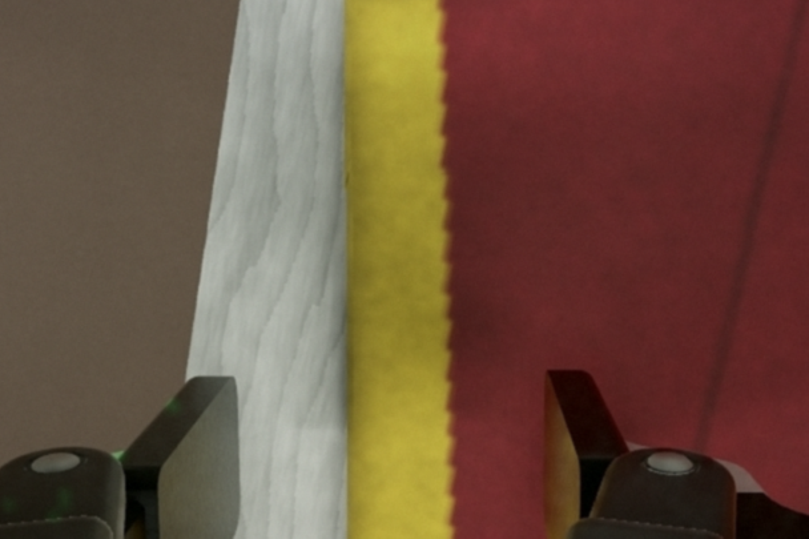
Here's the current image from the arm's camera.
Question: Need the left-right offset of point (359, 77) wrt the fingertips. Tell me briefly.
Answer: From here, 0.005 m to the left.

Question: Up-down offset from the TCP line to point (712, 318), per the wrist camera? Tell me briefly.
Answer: Point (712, 318) is 0.014 m up.

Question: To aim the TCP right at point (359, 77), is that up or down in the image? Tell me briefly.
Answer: In the picture, up.

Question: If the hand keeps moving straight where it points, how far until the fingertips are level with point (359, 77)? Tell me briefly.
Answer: That'd be 0.013 m.

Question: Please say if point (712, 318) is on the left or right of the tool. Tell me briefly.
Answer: I'd say right.

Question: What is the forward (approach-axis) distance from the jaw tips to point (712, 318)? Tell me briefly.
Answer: 0.013 m.

